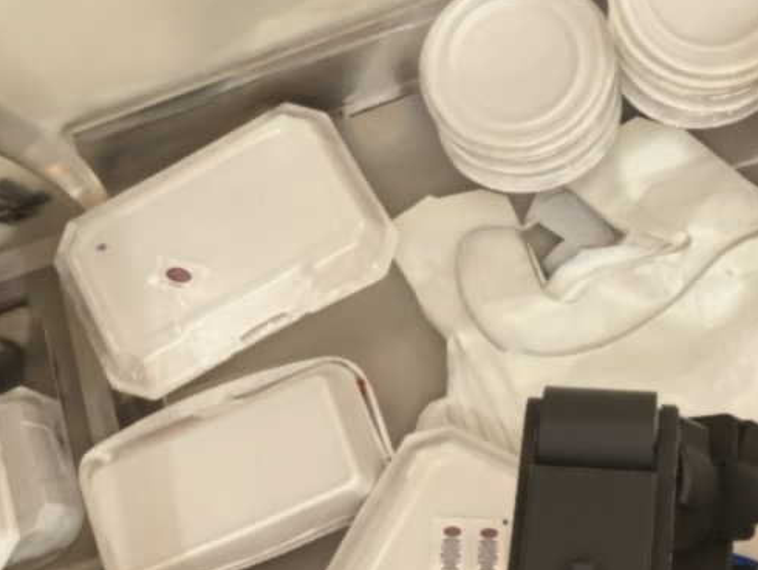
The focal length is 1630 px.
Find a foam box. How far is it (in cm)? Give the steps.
Location: (280, 219)
Edges: (83, 324), (361, 175)
Span in the image = √((361 - 83)² + (324 - 175)²) = 315 px
True span ≈ 22.9 cm
Depth = focal length × true span / span in the image = 1630 × 22.9 / 315 = 118.5 cm
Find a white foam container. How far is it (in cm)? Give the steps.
Location: (283, 462)
Edges: (92, 529), (382, 420)
Span in the image = √((382 - 92)² + (529 - 420)²) = 310 px
True span ≈ 21.2 cm
Depth = focal length × true span / span in the image = 1630 × 21.2 / 310 = 111.5 cm
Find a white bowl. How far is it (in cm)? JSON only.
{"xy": [730, 14], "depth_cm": 111.0}
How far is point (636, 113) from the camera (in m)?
1.247
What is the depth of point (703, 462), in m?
0.908
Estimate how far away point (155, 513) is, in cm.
111.4
